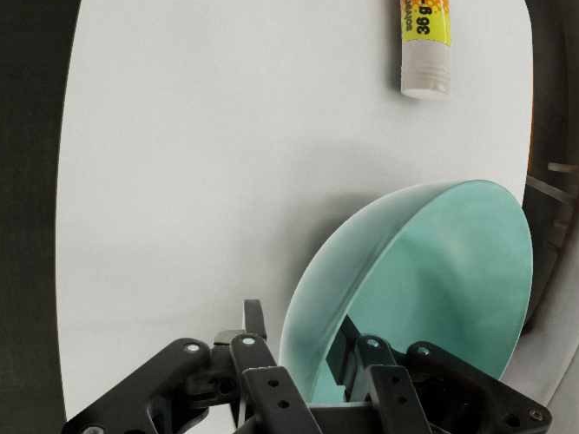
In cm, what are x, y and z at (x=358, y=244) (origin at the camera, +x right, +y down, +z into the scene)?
(2.6, 1.0, 13.7)

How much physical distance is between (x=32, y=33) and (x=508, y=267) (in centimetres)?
83.6

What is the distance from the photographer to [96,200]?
0.138m

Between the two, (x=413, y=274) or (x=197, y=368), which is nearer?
(x=197, y=368)

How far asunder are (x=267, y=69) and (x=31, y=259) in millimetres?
714

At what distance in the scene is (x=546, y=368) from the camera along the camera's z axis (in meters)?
1.014

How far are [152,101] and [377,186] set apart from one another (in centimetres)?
12.9

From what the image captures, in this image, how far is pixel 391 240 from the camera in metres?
0.125

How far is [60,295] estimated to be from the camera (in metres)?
0.135

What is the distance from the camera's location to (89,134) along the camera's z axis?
0.435 feet

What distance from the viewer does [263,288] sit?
184mm

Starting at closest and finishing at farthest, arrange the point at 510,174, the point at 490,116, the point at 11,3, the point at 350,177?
the point at 350,177 < the point at 490,116 < the point at 510,174 < the point at 11,3

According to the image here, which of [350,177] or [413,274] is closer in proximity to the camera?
[350,177]

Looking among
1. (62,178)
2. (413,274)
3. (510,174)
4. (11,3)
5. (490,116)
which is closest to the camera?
(62,178)

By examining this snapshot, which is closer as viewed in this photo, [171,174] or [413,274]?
[171,174]

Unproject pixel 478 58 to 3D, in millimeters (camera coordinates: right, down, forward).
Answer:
(146, -121, 243)

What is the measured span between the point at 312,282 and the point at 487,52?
23.9cm

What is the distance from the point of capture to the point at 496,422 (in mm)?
82

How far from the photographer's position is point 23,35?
55.0 cm

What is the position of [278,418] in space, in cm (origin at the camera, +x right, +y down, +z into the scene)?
(-0.1, 4.5, 7.5)

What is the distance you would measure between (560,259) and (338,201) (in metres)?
1.331

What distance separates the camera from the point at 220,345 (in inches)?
4.88

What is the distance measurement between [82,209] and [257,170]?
80mm
